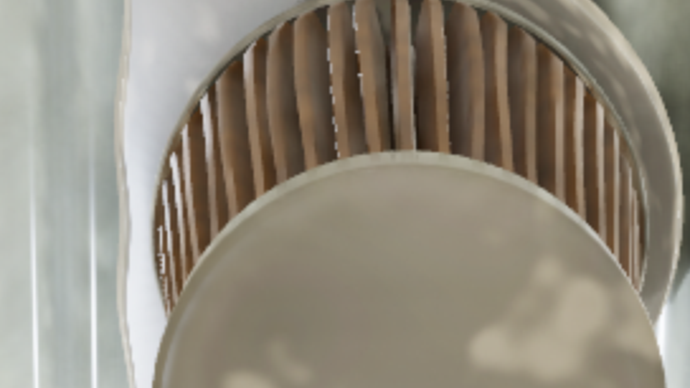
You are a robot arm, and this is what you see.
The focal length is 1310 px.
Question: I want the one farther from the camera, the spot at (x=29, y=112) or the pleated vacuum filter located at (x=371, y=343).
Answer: The spot at (x=29, y=112).

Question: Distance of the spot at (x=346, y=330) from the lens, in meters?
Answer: Roughly 0.122 m.

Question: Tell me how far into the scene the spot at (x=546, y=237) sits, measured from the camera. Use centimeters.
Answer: Roughly 11.9 cm.

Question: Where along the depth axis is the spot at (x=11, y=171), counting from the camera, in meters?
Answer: Roughly 0.213 m.

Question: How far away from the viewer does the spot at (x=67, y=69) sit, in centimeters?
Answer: Roughly 20.6 cm.

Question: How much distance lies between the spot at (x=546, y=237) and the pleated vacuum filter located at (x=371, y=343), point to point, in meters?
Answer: Roughly 0.019 m.

